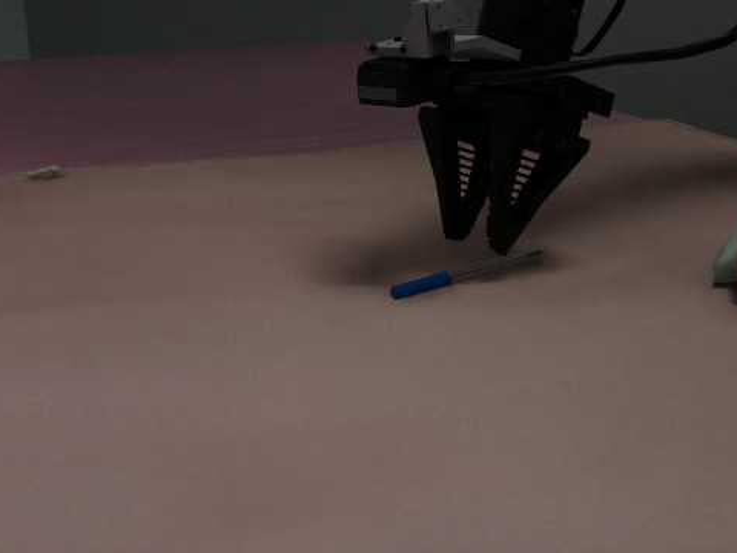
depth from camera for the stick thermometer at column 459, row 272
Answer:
64.8 cm.
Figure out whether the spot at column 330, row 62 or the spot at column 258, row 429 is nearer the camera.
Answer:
The spot at column 258, row 429.
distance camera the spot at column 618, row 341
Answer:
54.5 cm.
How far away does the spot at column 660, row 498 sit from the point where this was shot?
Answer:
39.3 cm.
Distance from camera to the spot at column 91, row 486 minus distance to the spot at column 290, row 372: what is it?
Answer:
-10.7 cm.
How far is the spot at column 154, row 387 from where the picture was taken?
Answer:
50.6 cm.
